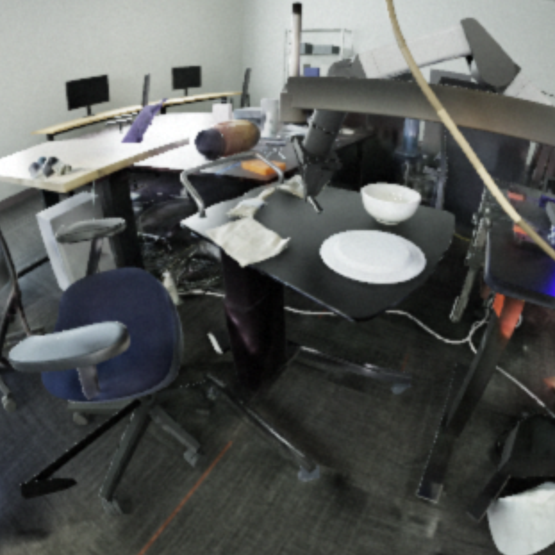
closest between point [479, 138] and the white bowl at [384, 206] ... the white bowl at [384, 206]
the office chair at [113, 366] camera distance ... 0.65 m
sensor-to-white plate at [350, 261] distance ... 0.57 m
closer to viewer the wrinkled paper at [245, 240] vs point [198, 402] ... the wrinkled paper at [245, 240]
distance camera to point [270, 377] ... 1.13 m
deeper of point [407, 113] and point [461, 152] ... point [461, 152]
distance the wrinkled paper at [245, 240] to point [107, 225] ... 0.53 m
